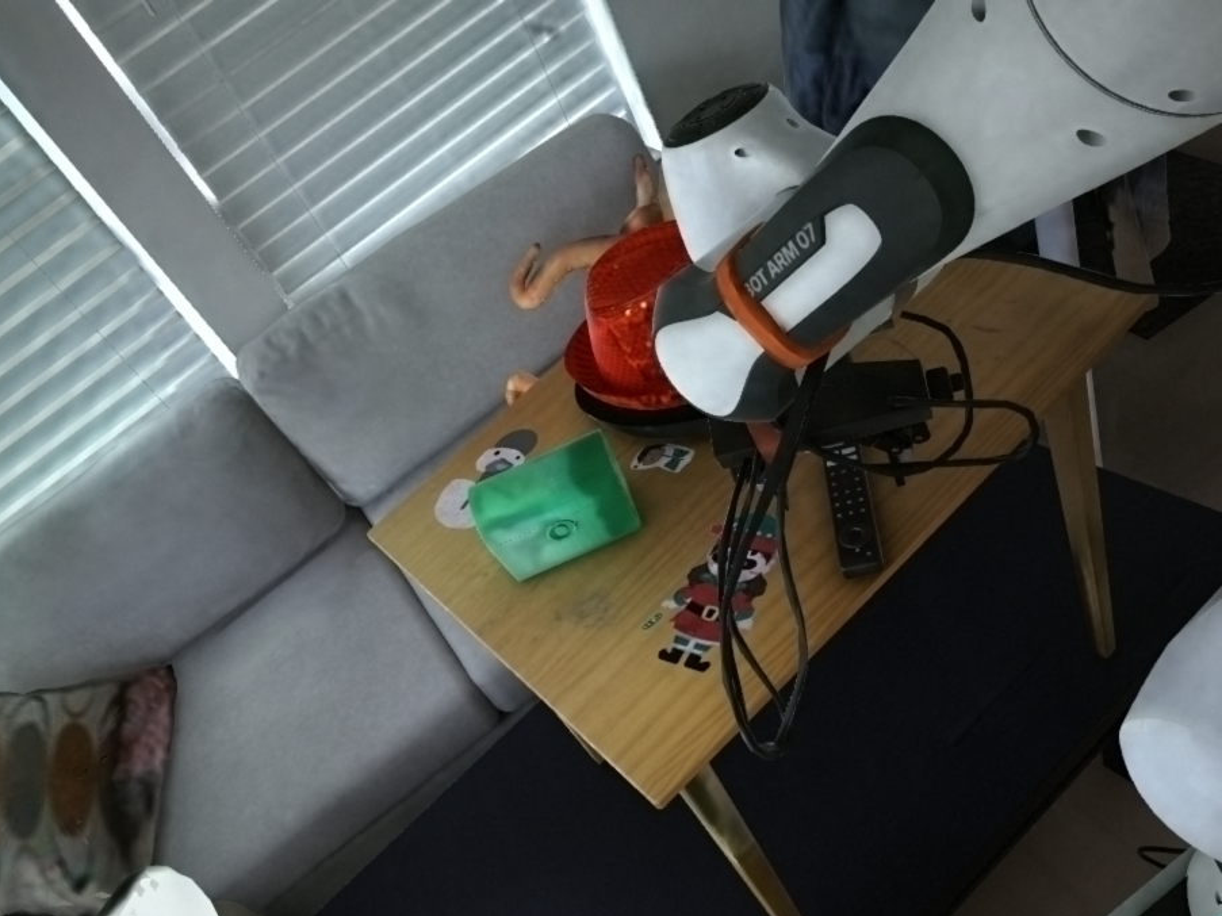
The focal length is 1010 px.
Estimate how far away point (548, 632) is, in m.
0.897
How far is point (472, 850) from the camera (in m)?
1.396
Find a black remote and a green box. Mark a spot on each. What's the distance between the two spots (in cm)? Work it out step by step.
Black remote: pixel (862, 556), depth: about 78.3 cm
Green box: pixel (555, 485), depth: about 89.6 cm
Offset across the image: about 24.3 cm
Depth offset = 89.6 - 78.3 = 11.3 cm
Total distance = sqrt(offset across the image^2 + depth offset^2) = sqrt(24.3^2 + 11.3^2) = 26.8 cm
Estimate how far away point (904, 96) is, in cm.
37.5
